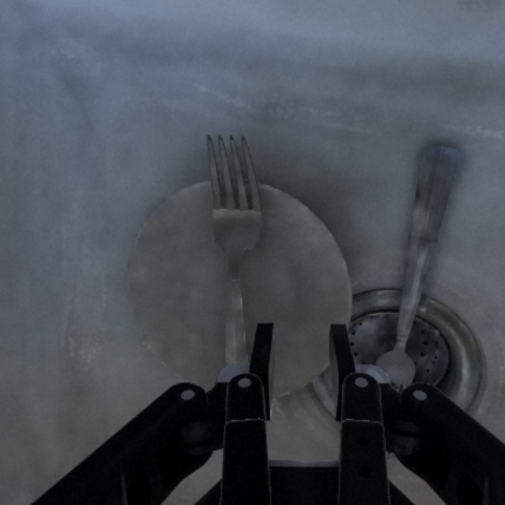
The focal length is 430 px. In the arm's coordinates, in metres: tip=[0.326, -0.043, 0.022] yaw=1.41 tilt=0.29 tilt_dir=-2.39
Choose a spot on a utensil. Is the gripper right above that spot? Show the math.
Utensil: pixel (434, 174)
Going straight down, the gripper lands at: (328, 292)
Gap right in the picture ≈ 0.057 m
Gap up in the picture ≈ 0.070 m
Picture right, in the arm's axes = (cos(yaw), sin(yaw)) = (cos(1.41), sin(1.41)) = (0.160, 0.987)
Picture up, in the arm's axes = (-sin(yaw), cos(yaw)) = (-0.987, 0.160)
Move = gap right × picture right + gap up × picture up = 0.057 × (0.160, 0.987) + 0.070 × (-0.987, 0.160) = (-0.060, 0.067) m
New position = tip + move = (0.326, -0.043) + (-0.060, 0.067) = (0.266, 0.024) m
Distance to move = √((-0.060)² + 0.067²) = 0.090 m
Lined up (within 0.02 m)? 0.090 ≥ 0.02, so no
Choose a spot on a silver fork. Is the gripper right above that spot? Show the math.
Silver fork: pixel (229, 230)
Going straight down, the gripper lands at: (328, 292)
Gap right in the picture ≈ -0.054 m
Gap up in the picture ≈ 0.039 m
Picture right, in the arm's axes = (cos(yaw), sin(yaw)) = (cos(1.41), sin(1.41)) = (0.160, 0.987)
Picture up, in the arm's axes = (-sin(yaw), cos(yaw)) = (-0.987, 0.160)
Move = gap right × picture right + gap up × picture up = -0.054 × (0.160, 0.987) + 0.039 × (-0.987, 0.160) = (-0.047, -0.047) m
New position = tip + move = (0.326, -0.043) + (-0.047, -0.047) = (0.279, -0.090) m
Distance to move = √((-0.047)² + (-0.047)²) = 0.066 m
Lined up (within 0.02 m)? 0.066 ≥ 0.02, so no
